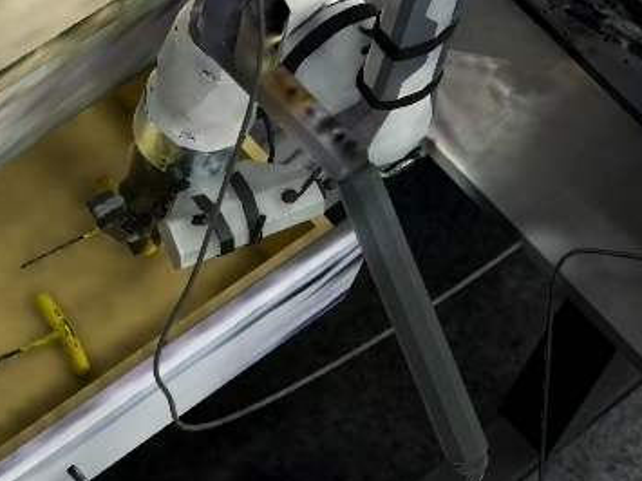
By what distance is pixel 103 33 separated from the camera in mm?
2547

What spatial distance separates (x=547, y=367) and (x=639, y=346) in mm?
75

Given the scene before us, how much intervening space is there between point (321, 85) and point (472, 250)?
3.458 ft

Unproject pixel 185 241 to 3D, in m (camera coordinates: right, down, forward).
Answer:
(-0.105, 0.001, 2.514)

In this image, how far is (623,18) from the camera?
2709 mm

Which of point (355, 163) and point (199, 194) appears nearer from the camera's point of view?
point (355, 163)

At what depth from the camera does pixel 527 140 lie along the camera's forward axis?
2.66 m

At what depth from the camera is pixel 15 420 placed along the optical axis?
2627 mm

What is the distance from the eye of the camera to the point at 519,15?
2718 millimetres

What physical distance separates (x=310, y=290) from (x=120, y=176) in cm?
20.6

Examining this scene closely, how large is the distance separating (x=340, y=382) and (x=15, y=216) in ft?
2.39

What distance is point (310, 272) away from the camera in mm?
2638

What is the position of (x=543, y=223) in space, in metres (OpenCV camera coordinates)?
(0.178, -0.014, 2.618)

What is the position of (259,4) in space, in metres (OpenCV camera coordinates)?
(-0.041, -0.157, 2.175)

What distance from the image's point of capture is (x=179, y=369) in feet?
8.46

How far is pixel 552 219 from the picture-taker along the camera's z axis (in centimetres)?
262.2

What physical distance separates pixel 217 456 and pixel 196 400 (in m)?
0.61

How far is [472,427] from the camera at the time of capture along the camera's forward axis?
2289mm

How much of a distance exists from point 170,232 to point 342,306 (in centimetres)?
92.6
